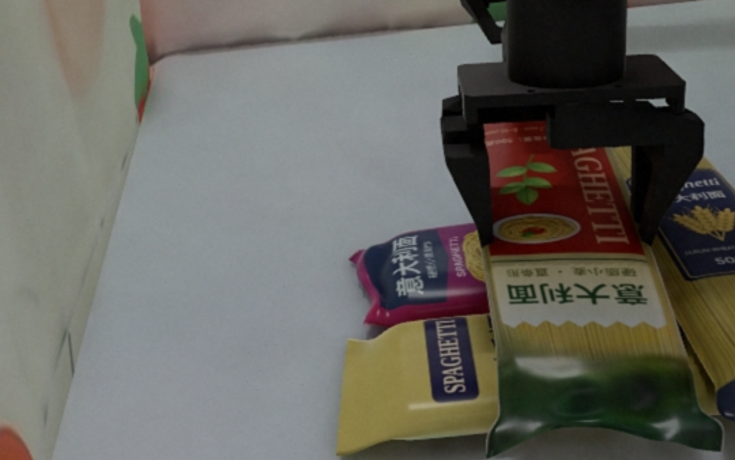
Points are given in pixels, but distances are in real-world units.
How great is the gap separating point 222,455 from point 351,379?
7.6 centimetres

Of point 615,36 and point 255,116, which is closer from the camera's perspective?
point 615,36

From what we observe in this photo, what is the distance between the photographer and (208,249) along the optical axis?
691mm

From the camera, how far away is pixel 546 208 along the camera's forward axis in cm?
53.8

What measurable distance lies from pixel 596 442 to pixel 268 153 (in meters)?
0.404

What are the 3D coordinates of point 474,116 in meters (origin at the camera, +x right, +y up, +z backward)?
(0.049, 0.053, -0.471)

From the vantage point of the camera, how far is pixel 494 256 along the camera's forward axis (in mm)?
506

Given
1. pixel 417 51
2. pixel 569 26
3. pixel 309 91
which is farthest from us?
pixel 417 51

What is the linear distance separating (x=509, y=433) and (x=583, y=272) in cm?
9.7

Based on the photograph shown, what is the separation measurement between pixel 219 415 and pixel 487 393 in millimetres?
146

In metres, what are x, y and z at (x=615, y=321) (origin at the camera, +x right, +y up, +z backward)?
(0.112, -0.041, -0.461)

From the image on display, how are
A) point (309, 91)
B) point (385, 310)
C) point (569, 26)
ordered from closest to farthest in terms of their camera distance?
point (569, 26) → point (385, 310) → point (309, 91)

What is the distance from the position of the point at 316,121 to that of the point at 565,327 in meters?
0.442

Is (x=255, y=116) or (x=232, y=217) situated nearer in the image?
(x=232, y=217)

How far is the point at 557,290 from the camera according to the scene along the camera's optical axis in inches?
18.95

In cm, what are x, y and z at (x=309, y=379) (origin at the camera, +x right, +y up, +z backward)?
(-3.2, -8.2, -56.1)

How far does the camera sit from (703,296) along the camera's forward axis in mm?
498

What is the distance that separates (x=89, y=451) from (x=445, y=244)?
0.777 ft

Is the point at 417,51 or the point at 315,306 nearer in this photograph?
the point at 315,306

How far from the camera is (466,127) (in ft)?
1.640

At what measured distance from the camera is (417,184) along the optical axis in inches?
29.38

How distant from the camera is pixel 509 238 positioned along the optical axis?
517 mm

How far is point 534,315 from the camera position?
1.536 ft
